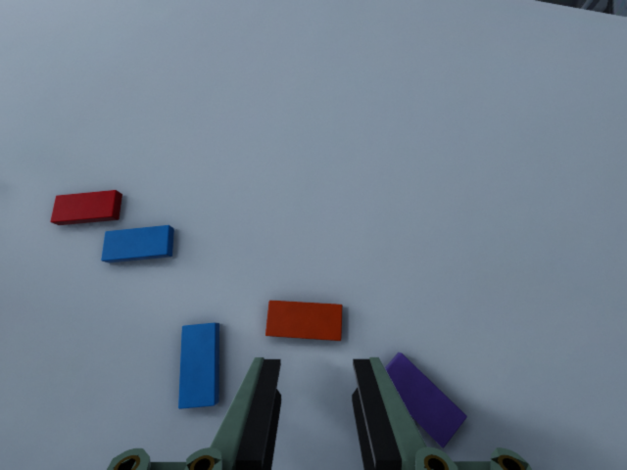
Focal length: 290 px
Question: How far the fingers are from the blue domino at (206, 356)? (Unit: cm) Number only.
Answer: 7.2

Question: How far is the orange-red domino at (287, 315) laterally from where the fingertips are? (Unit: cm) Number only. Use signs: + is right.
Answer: -1.7

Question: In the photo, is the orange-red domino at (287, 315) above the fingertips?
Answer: yes

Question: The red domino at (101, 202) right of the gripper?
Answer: no

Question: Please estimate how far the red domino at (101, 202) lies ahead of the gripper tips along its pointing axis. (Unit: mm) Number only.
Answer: 84

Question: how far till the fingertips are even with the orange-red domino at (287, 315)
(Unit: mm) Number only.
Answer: 42

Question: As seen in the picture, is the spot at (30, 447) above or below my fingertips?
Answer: below

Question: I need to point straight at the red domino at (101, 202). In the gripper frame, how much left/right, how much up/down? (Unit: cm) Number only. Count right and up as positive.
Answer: (-14.8, 7.6)

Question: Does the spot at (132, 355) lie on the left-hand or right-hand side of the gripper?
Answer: left

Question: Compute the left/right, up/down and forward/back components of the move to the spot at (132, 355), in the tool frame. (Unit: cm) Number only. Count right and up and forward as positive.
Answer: (-11.1, -1.4, 4.2)

